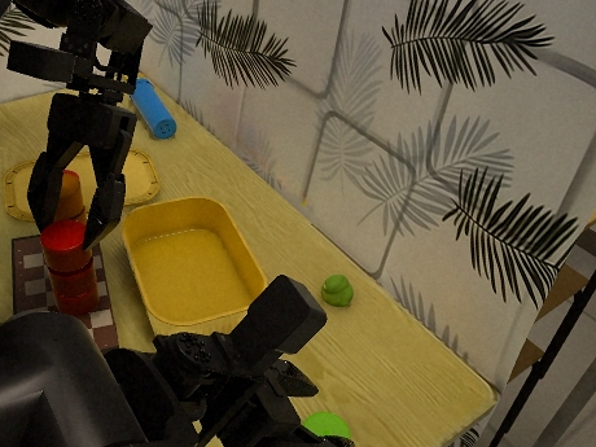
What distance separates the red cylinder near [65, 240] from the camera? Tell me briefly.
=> 26.3 inches from the camera.
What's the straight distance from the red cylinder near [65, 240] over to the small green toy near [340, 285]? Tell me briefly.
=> 14.7 inches or so.
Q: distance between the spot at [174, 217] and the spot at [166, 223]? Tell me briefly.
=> I'd say 0.6 inches.
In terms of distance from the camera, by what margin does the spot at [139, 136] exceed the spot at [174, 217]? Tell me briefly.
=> 8.6 inches.
